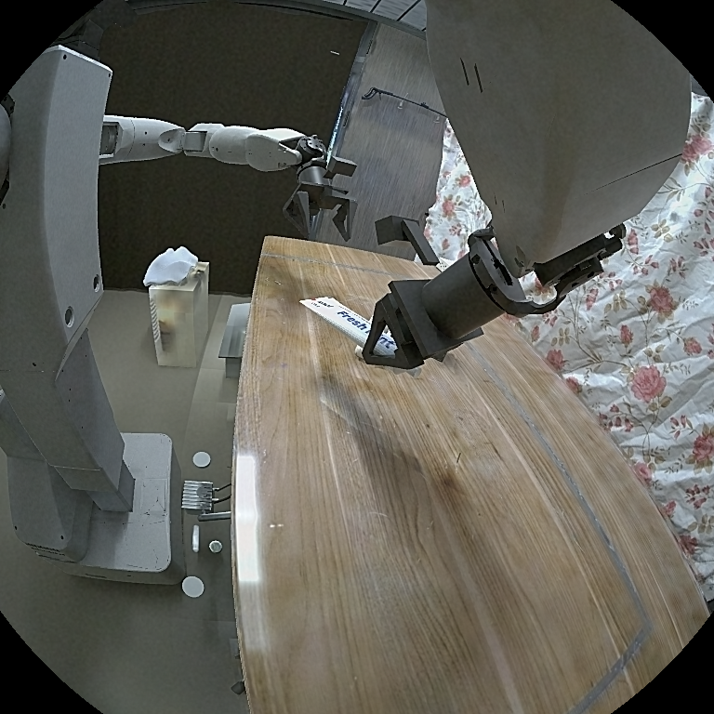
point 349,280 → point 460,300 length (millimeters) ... 584
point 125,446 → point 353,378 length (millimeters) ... 913
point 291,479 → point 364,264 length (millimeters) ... 763
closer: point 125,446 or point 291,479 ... point 291,479
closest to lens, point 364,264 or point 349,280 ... point 349,280
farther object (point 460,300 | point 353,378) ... point 353,378
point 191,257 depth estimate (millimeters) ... 1438
